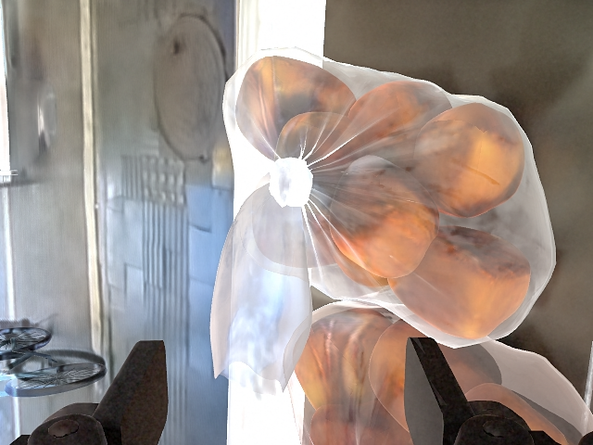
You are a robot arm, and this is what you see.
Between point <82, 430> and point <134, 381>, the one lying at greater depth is point <134, 381>.
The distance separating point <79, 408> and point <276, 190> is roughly 15 centimeters.
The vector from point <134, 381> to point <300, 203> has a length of 14 centimeters.
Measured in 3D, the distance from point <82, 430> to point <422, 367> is 7 centimeters.
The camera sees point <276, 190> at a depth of 25 centimeters.
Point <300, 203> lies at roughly 25 centimeters from the camera.
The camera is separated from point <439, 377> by 13 centimeters.
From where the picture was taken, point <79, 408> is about 12 centimeters away.
